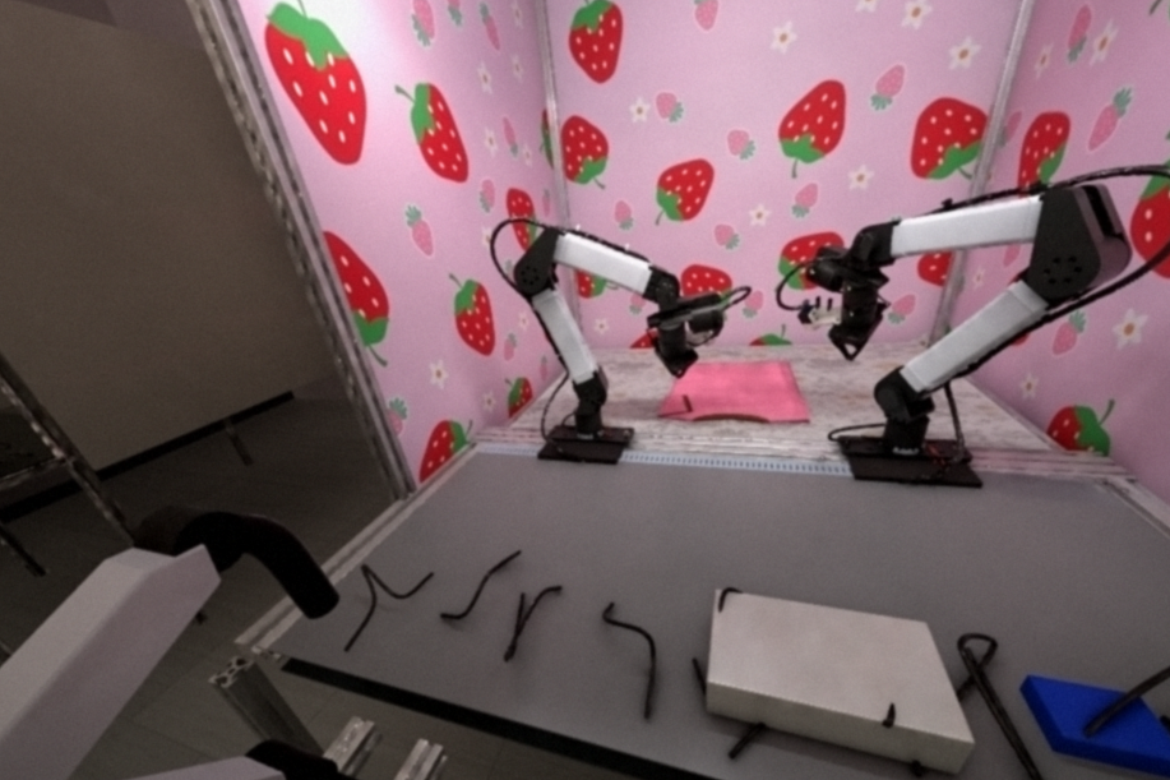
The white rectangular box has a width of 5.2 inches.
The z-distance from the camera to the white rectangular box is 17.4 inches.
